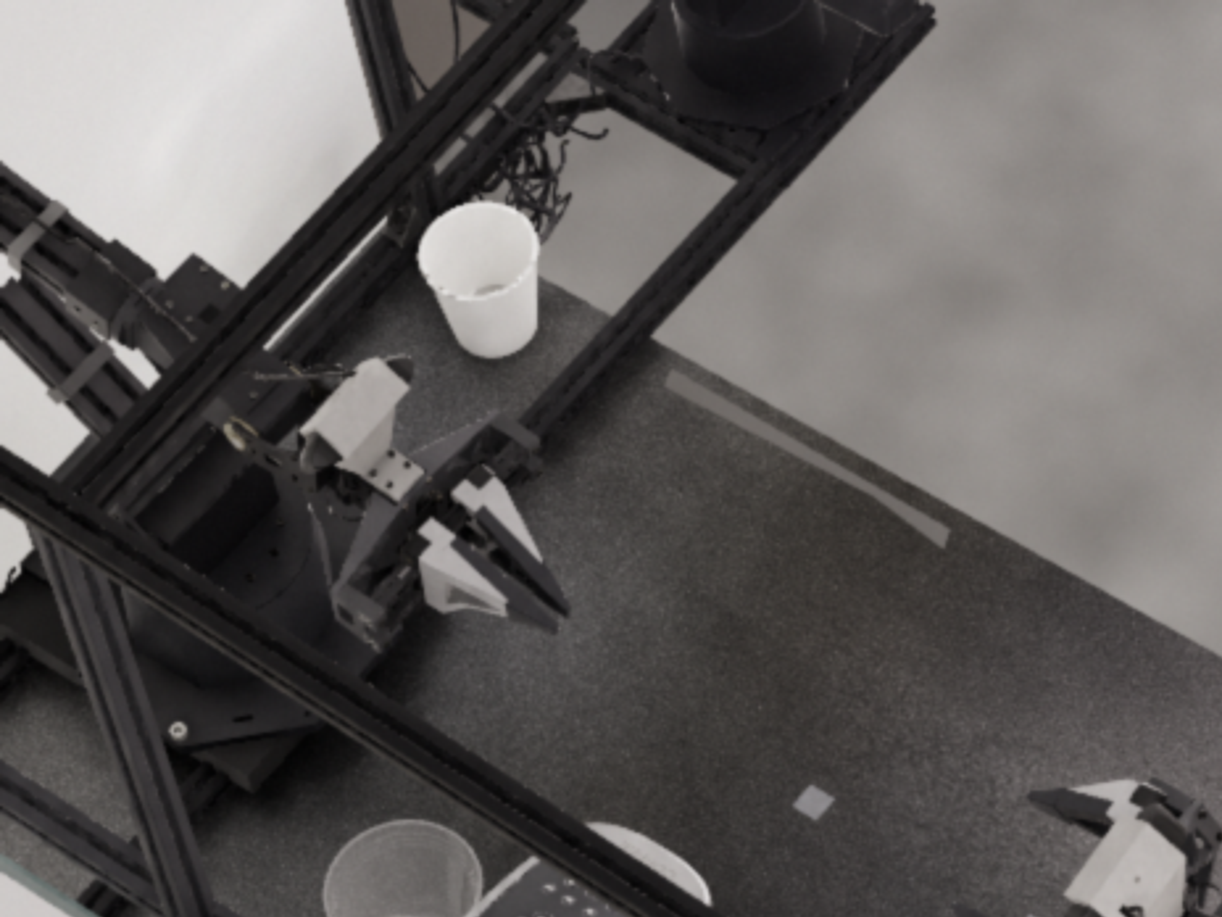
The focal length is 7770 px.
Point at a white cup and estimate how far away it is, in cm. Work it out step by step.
Pixel: (493, 246)
Edges: (478, 203), (478, 355)
Apparent size = 355 - 203 = 152 px
Real size ~ 9.9 cm
Distance = focal length * real size / apparent size = 7770 * 9.9 / 152 = 506.1 cm
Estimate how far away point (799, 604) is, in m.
4.873
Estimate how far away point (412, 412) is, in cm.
497.8
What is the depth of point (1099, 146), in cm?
596.5
